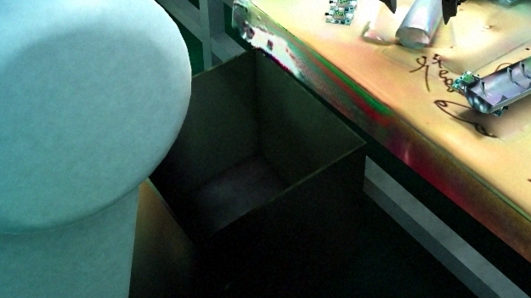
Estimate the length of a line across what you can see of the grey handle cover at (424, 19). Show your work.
Real span ≈ 3.3 cm
Opposite edges: (408, 10), (437, 27)
Apparent span = √((437 − 408)² + (27 − 10)²) = 34 px
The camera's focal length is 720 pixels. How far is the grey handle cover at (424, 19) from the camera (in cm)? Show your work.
Depth = focal length × real span / apparent span = 720 × 3.3 / 34 = 69.9 cm
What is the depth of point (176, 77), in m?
0.369
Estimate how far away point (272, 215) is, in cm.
109.2
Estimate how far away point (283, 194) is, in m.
1.087
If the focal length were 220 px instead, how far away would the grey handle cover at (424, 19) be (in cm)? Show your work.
Depth = focal length × real span / apparent span = 220 × 3.3 / 34 = 21.4 cm
